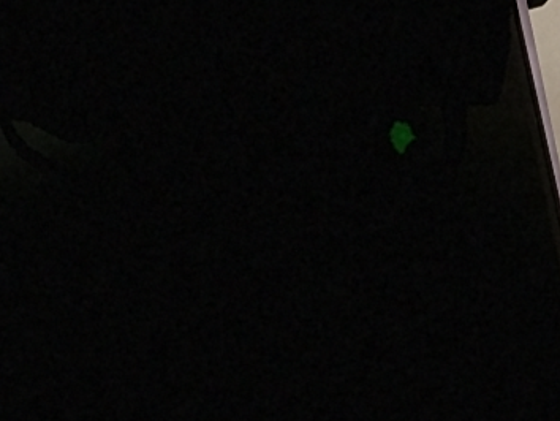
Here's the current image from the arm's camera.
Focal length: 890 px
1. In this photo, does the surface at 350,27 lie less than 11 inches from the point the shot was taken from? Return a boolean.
True
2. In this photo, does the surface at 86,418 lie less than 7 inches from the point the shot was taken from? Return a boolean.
True
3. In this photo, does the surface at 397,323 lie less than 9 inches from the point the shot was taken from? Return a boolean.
True
